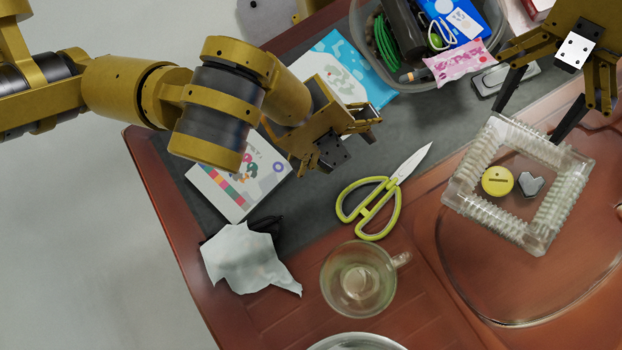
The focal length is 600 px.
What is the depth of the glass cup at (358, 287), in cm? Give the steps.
True span ≈ 10.9 cm
Endpoints: (351, 318), (371, 241)
Span in pixels = √((371 - 351)² + (318 - 241)²) = 80 px
Distance from the camera = focal length · true span / span in pixels = 600 · 10.9 / 80 = 81.8 cm
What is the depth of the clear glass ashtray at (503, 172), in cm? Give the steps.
True span ≈ 17.1 cm
Endpoints: (465, 151), (569, 210)
Span in pixels = √((569 - 465)² + (210 - 151)²) = 120 px
Distance from the camera = focal length · true span / span in pixels = 600 · 17.1 / 120 = 85.5 cm
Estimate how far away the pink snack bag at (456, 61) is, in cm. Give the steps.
True span ≈ 8.6 cm
Endpoints: (432, 72), (486, 49)
Span in pixels = √((486 - 432)² + (72 - 49)²) = 59 px
Distance from the camera = focal length · true span / span in pixels = 600 · 8.6 / 59 = 87.5 cm
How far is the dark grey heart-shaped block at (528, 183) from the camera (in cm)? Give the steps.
True span ≈ 3.8 cm
Endpoints: (518, 176), (539, 191)
Span in pixels = √((539 - 518)² + (191 - 176)²) = 26 px
Distance from the camera = focal length · true span / span in pixels = 600 · 3.8 / 26 = 87.7 cm
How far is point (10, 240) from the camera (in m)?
1.56
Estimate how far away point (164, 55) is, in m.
1.66
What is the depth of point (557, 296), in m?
0.87
